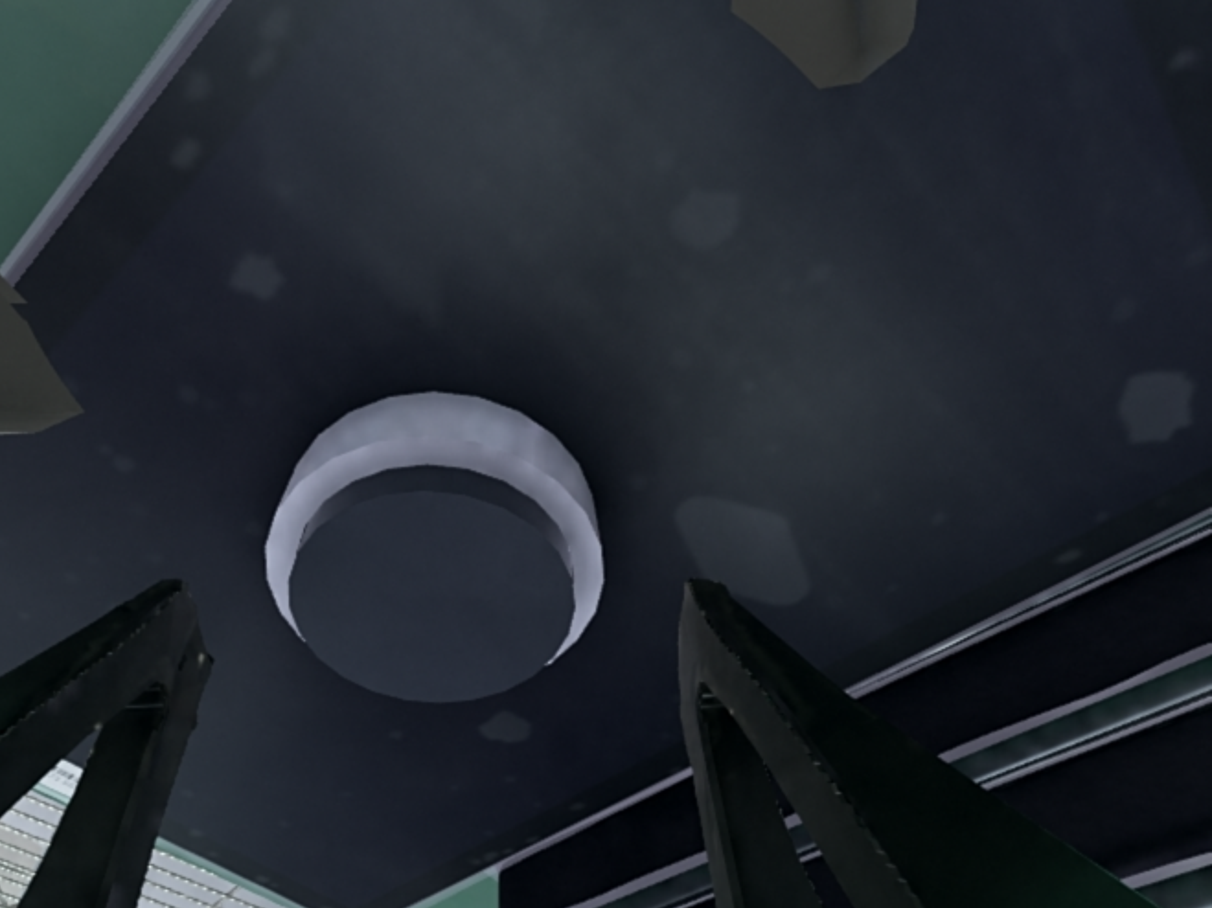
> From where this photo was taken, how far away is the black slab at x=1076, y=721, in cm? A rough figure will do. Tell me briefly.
The camera sees the black slab at x=1076, y=721 at a depth of 15 centimeters.
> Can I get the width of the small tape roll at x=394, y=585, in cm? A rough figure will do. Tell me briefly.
Edge to edge, the small tape roll at x=394, y=585 spans 5 centimeters.
